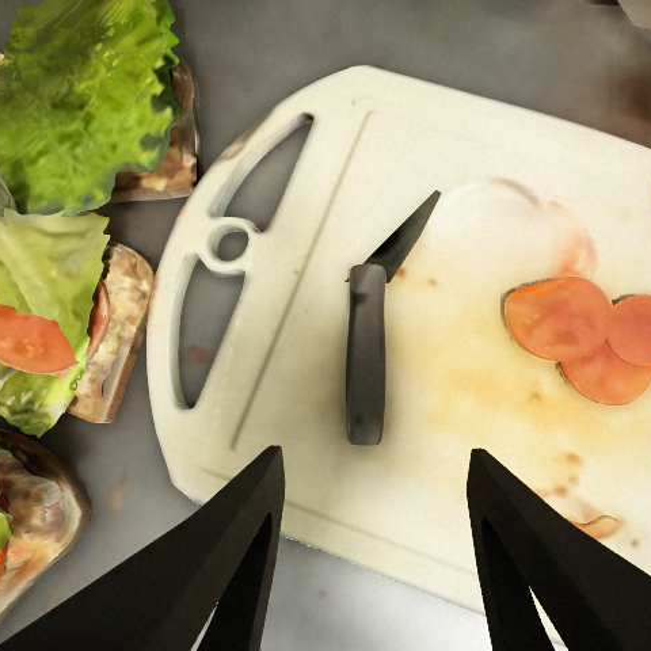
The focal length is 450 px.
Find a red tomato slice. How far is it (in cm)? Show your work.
Position in the image: (604, 383)
Opposite edges: (575, 359), (642, 392)
Size in the image = sqrt((642 - 575)^2 + (392 - 359)^2) = 75 px
Real size ≈ 3.7 cm
Distance = focal length * real size / size in the image = 450 * 3.7 / 75 = 22.2 cm
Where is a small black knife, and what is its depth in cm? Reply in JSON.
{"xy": [364, 417], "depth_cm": 22.4}
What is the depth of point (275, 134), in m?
0.277
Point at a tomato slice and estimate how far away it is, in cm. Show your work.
Position in the image: (30, 339)
Opposite edges: (19, 370), (37, 316)
Size in the image = sqrt((37 - 19)^2 + (370 - 316)^2) = 57 px
Real size ≈ 2.9 cm
Distance = focal length * real size / size in the image = 450 * 2.9 / 57 = 22.9 cm
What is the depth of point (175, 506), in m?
0.242
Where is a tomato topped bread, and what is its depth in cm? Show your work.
Position in the image: (99, 400)
Opposite edges: (93, 421), (134, 251)
Size in the image = sqrt((134 - 93)^2 + (421 - 251)^2) = 175 px
Real size ≈ 9.7 cm
Distance = focal length * real size / size in the image = 450 * 9.7 / 175 = 24.9 cm
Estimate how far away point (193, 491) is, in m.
0.233
